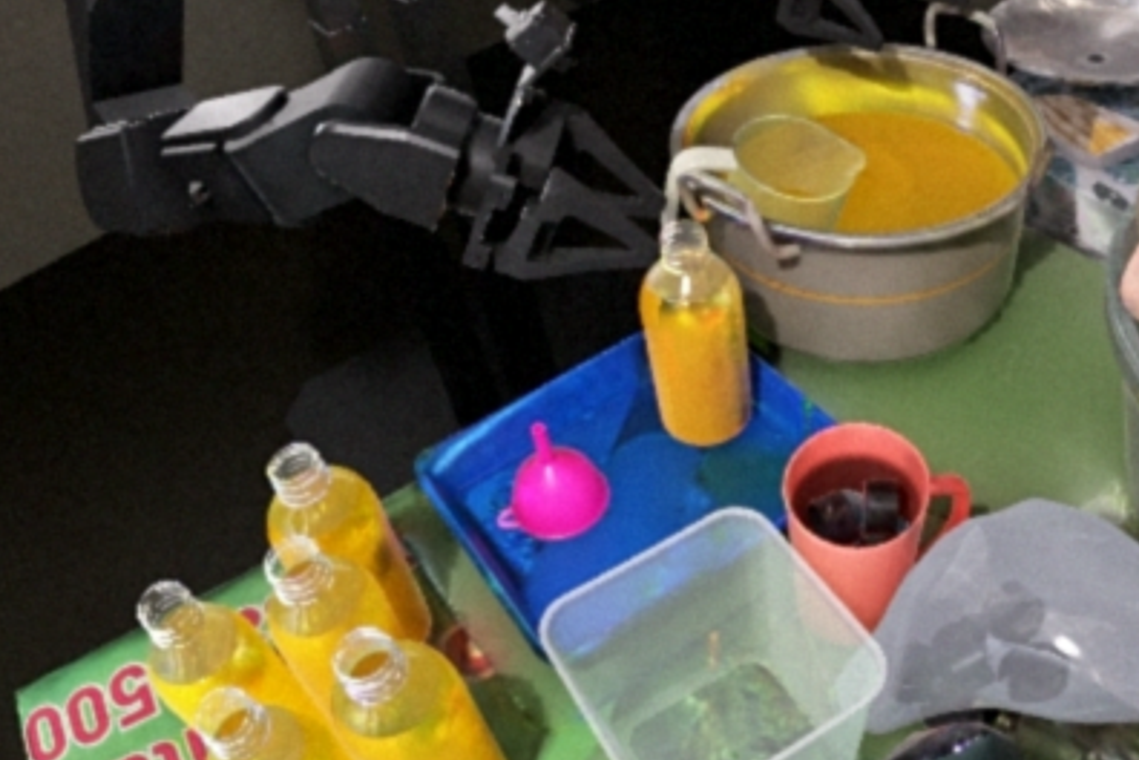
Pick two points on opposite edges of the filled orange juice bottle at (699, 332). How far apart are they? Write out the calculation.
True size ≈ 6.0 cm
Opposite edges: (647, 338), (744, 327)
Size in the image = √((744 - 647)² + (338 - 327)²) = 98 px
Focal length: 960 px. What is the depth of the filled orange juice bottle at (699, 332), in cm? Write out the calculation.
Distance from the camera = focal length × true size / size in the image = 960 × 6.0 / 98 = 58.8 cm
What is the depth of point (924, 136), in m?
0.704
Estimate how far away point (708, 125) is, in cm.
72.1
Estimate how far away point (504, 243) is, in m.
0.524
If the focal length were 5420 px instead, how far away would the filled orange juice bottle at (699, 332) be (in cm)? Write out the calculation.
Distance from the camera = focal length × true size / size in the image = 5420 × 6.0 / 98 = 331.8 cm
